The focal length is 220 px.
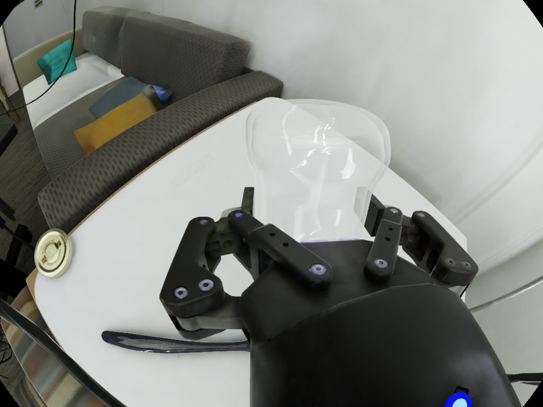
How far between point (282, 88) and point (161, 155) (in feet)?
1.567

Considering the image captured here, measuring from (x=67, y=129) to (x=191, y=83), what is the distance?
519mm

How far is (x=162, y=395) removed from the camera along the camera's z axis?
0.148 m

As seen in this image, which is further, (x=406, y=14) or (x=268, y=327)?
(x=406, y=14)

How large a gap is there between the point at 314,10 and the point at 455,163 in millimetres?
595

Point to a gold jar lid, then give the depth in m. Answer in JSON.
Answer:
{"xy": [47, 252], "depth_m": 0.174}

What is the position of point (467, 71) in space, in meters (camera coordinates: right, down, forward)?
(0.480, -0.324, 0.325)

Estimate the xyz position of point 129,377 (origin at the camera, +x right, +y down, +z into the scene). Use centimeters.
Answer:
(-14.7, 18.0, 14.7)

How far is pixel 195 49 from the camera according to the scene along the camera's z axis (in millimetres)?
519

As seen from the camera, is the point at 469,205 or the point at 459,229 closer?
the point at 469,205

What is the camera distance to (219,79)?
1.854 ft

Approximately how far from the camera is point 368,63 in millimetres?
480

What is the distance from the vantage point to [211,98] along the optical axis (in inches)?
20.01

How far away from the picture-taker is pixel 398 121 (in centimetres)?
53.5

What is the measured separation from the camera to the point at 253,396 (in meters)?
0.041

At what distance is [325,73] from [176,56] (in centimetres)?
47.3

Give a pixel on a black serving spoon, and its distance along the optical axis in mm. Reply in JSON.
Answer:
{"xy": [123, 342], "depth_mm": 158}

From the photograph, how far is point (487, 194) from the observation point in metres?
0.459

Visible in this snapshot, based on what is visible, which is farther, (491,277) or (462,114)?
(491,277)
